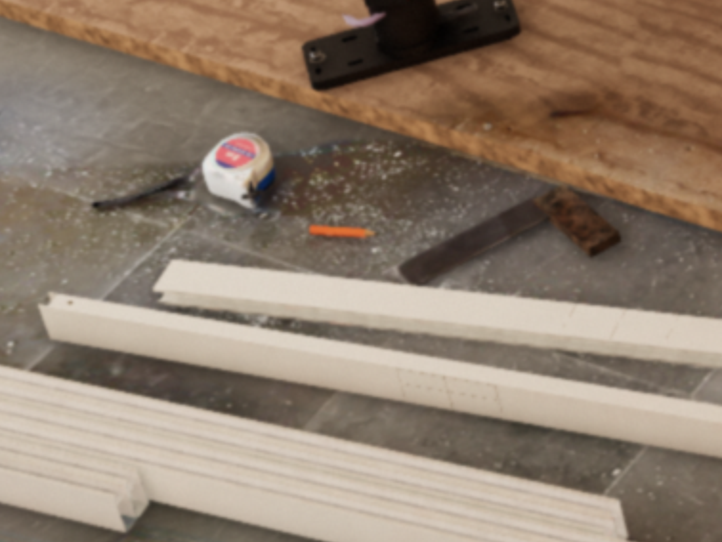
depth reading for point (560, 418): 3.1 metres
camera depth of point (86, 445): 3.2 metres
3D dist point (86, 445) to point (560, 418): 0.4 metres
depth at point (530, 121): 3.4 metres
